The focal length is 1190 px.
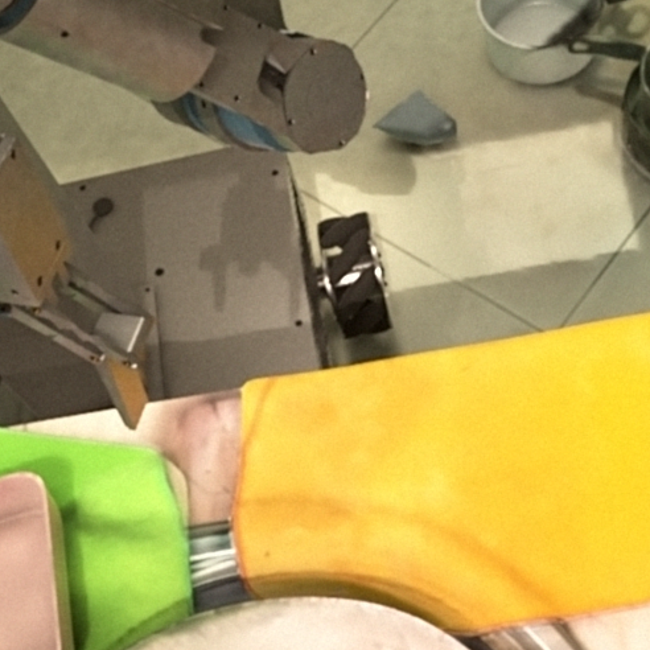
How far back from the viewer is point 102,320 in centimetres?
64.6

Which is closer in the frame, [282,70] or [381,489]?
[282,70]

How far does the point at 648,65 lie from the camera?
1.768m

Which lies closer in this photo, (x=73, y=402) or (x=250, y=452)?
(x=250, y=452)

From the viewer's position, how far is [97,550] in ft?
2.593

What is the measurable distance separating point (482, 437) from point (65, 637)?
290 mm

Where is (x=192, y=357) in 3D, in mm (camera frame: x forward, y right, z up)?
(1474, -162, -39)

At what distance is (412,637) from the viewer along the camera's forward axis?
70.4 centimetres

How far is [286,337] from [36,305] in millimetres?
870

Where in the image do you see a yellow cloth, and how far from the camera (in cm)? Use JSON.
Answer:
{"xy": [367, 504], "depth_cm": 78.0}

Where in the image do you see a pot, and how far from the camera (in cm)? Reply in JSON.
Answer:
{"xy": [542, 8], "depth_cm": 202.4}

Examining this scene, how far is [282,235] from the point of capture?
153.2 cm

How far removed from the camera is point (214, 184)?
5.209ft

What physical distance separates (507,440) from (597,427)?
0.197ft

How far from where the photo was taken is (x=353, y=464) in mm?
796

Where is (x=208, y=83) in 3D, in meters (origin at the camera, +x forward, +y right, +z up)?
(0.612, -0.060, 0.124)

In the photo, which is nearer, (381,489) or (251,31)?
(251,31)

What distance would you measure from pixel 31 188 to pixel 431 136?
53.58 inches

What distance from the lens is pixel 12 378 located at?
135.1 centimetres
